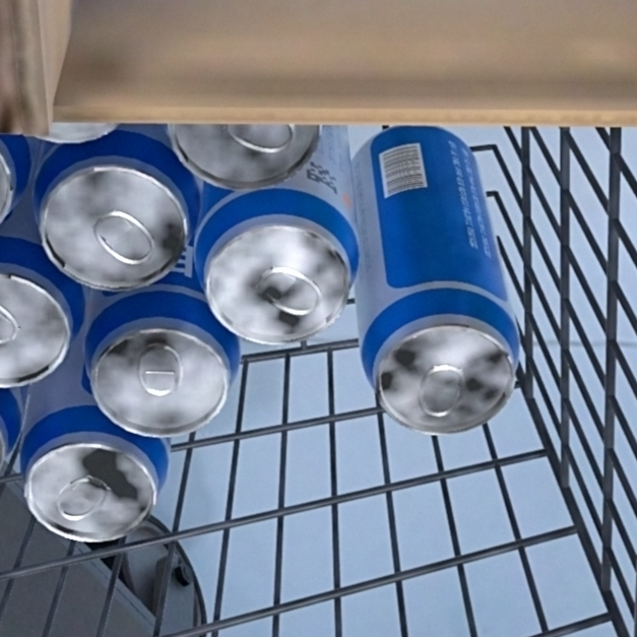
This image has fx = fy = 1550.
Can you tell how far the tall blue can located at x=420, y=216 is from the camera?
approximately 655 mm
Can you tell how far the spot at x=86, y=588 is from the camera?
approximately 1111 mm
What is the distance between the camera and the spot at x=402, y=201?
approximately 668 mm
